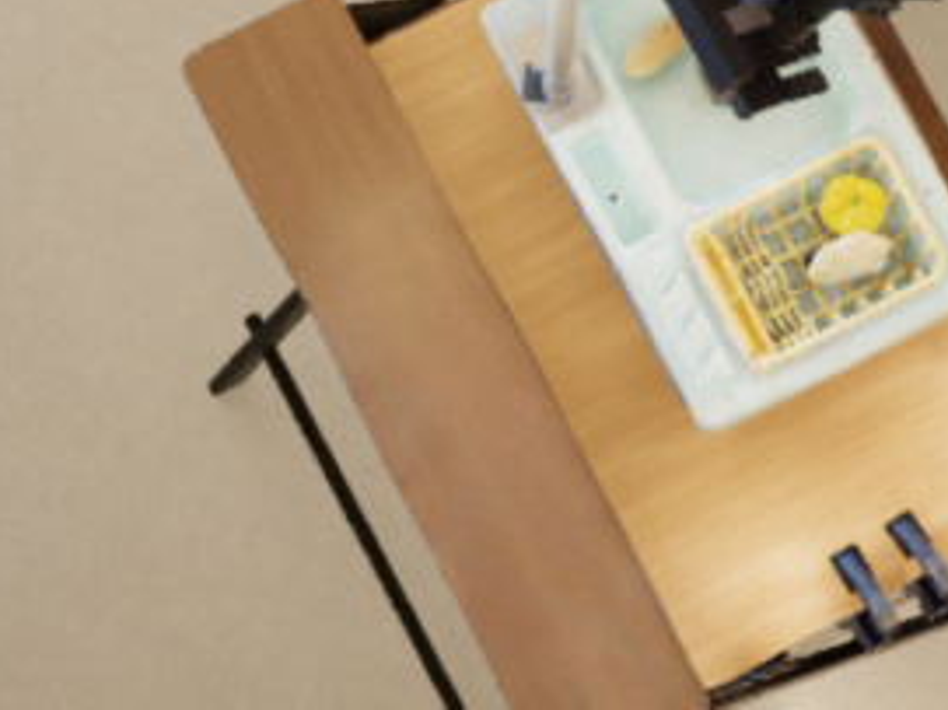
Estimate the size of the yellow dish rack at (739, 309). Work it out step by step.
True span ≈ 18.2 cm
Edge pixels: (713, 306), (916, 201)
Span in pixels = √((916 − 713)² + (306 − 201)²) = 229 px
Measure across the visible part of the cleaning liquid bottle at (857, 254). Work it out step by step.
True span ≈ 6.5 cm
Edge pixels: (808, 266), (887, 247)
Span in pixels = √((887 − 808)² + (266 − 247)²) = 81 px
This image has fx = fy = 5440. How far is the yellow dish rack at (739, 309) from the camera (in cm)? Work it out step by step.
Distance = focal length × true span / span in pixels = 5440 × 18.2 / 229 = 432.3 cm
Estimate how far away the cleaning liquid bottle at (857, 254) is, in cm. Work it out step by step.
Distance = focal length × true span / span in pixels = 5440 × 6.5 / 81 = 436.5 cm
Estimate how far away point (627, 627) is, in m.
4.24
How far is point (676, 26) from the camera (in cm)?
438.8
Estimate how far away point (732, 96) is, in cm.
426.7
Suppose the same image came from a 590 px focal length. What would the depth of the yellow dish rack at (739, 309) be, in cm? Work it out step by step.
Distance = focal length × true span / span in pixels = 590 × 18.2 / 229 = 46.9 cm
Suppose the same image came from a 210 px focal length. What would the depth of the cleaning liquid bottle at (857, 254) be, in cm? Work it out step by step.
Distance = focal length × true span / span in pixels = 210 × 6.5 / 81 = 16.9 cm
